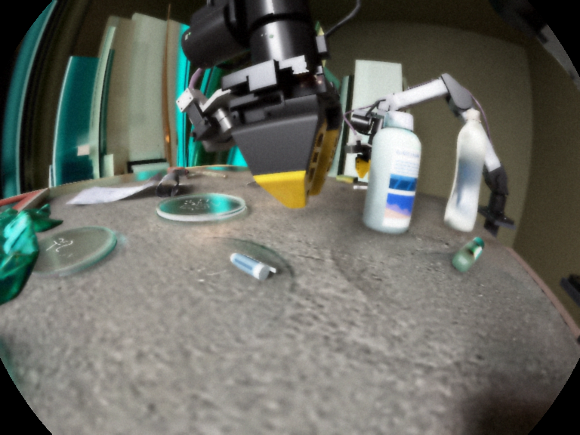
Which is more close to camera, the clear glass disc near (52,257) or the white paper near (101,197)? Answer in JSON. -> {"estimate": "clear glass disc"}
Report the depth value at the white plastic bottle near (465,192). Give it in cm. Answer in JSON. -> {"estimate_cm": 30.9}
Estimate the camera's range to point (363,159). Give it in cm. Answer in JSON. -> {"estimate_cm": 67.9}
What's the distance from my viewpoint to point (274,57)? Give it in cm. Answer in JSON. -> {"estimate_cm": 12.8}
Estimate depth: point (491,199). Give it in cm. Answer in JSON. -> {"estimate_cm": 48.8}
